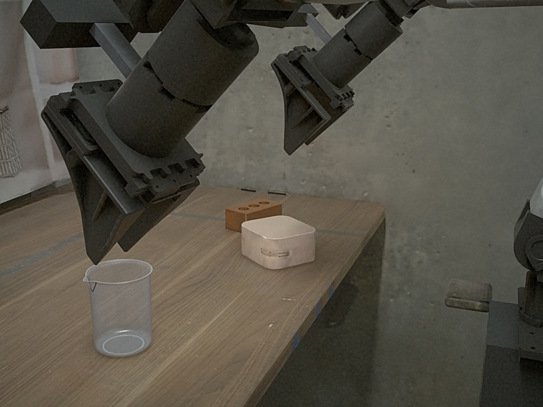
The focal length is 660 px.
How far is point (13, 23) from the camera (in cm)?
127.3
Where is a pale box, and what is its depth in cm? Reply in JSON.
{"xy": [287, 237], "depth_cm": 102.5}
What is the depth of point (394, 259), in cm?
141.5
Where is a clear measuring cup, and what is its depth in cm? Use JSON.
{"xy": [130, 290], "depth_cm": 73.6}
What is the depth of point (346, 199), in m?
1.422
